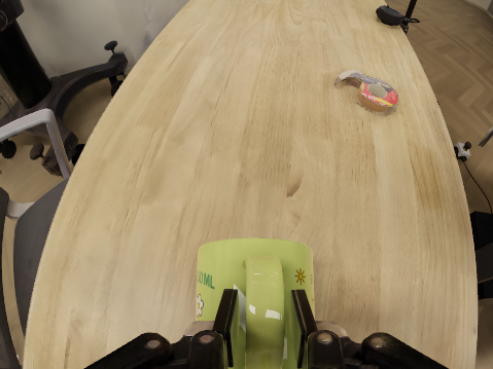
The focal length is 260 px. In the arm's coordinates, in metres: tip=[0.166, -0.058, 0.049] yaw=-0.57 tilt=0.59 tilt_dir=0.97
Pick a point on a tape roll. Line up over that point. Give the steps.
Tape roll: pixel (386, 103)
Where the gripper would land: (264, 306)
Error right in the image ≈ 0.166 m
Error up in the image ≈ 0.242 m
Image right, in the arm's axes = (cos(yaw), sin(yaw)) = (cos(-0.57), sin(-0.57)) = (0.842, -0.540)
Image up, in the arm's axes = (-sin(yaw), cos(yaw)) = (0.540, 0.842)
Move = error right * image right + error up * image up = 0.166 * (0.842, -0.540) + 0.242 * (0.540, 0.842) = (0.270, 0.114) m
New position = tip + move = (0.166, -0.058) + (0.270, 0.114) = (0.436, 0.056) m
Length of the move = sqrt(0.270^2 + 0.114^2) = 0.293 m
Lined up already (within 0.02 m)? 0.293 >= 0.02, so no
